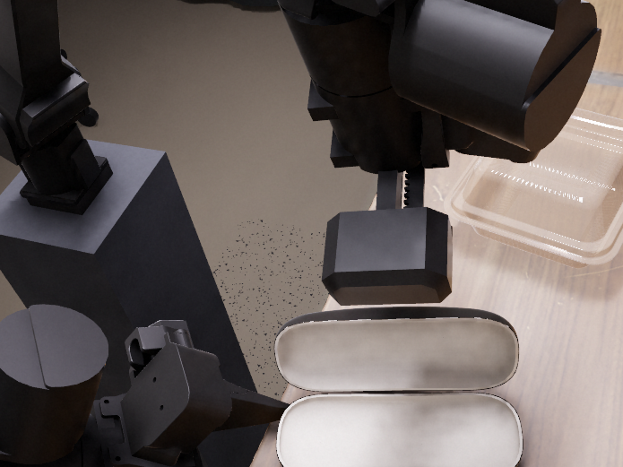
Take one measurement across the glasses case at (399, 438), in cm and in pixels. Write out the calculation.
Real size ≈ 16.6 cm
Opposite edges: (276, 438), (523, 438)
Apparent size = 523 - 276 = 247 px
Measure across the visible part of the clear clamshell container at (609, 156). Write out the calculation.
Real size ≈ 12.5 cm
Opposite edges: (515, 248), (599, 112)
Apparent size = sqrt((599 - 515)^2 + (248 - 112)^2) = 160 px
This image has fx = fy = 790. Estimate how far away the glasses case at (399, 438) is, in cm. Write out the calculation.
Distance from the camera = focal length * real size / apparent size = 790 * 16.6 / 247 = 53.1 cm
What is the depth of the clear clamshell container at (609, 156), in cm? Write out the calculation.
Distance from the camera = focal length * real size / apparent size = 790 * 12.5 / 160 = 61.7 cm
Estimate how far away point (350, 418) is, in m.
0.559
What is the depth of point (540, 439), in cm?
53.6
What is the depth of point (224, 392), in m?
0.453
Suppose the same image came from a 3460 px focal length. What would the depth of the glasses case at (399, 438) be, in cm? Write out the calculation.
Distance from the camera = focal length * real size / apparent size = 3460 * 16.6 / 247 = 232.5 cm
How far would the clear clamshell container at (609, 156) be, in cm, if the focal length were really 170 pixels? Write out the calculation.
Distance from the camera = focal length * real size / apparent size = 170 * 12.5 / 160 = 13.3 cm
